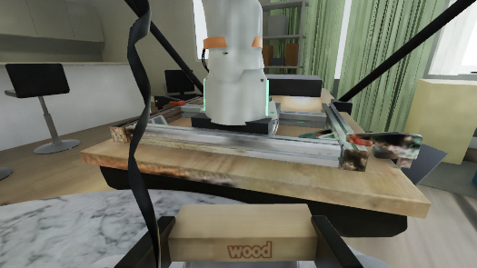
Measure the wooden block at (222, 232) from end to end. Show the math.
Actual size ≈ 7.1 cm
Endpoints: (170, 233), (315, 232)
Apparent size = √((315 − 170)² + (233 − 232)²) = 145 px
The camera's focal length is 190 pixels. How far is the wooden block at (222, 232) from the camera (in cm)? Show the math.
Distance from the camera = focal length × actual size ÷ apparent size = 190 × 7.1 ÷ 145 = 9.3 cm
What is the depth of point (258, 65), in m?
0.380
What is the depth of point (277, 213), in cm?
10.7
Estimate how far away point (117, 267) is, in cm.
6.5
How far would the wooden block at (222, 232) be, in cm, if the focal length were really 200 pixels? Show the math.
Distance from the camera = focal length × actual size ÷ apparent size = 200 × 7.1 ÷ 145 = 9.8 cm
